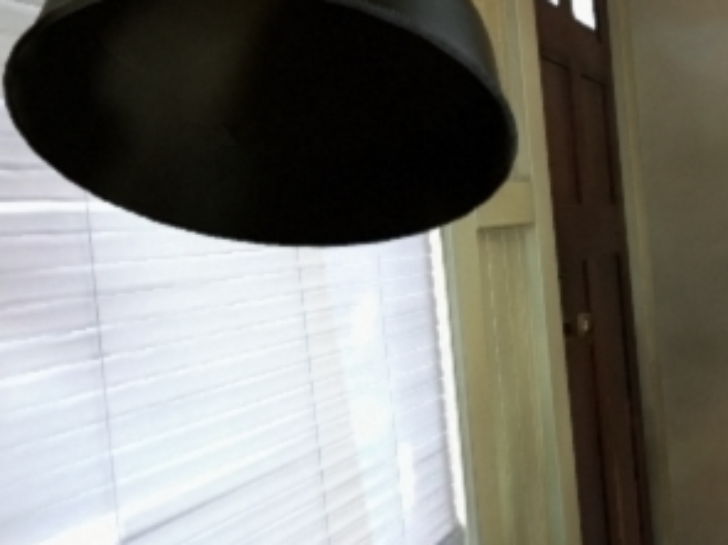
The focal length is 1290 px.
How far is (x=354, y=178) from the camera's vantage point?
0.644 m

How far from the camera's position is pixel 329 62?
632 mm

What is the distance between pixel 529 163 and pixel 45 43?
145.4cm

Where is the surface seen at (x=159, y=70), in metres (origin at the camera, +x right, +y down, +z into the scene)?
(-0.095, -0.096, 0.623)

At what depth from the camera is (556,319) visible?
2035 mm

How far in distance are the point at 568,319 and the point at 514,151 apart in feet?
5.834

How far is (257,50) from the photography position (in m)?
0.631

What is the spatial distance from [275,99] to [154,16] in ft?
0.242

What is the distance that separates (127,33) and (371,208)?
139mm

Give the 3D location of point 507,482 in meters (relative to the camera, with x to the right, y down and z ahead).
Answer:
(0.198, 0.288, 1.767)

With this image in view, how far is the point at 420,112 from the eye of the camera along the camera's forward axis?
0.623 m

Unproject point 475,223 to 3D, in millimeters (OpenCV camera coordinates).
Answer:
(144, -64, 1657)

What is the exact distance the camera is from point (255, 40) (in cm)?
62.8

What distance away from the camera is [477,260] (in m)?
1.655

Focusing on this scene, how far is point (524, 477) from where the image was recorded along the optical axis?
1853 millimetres

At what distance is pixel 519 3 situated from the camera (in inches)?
77.48
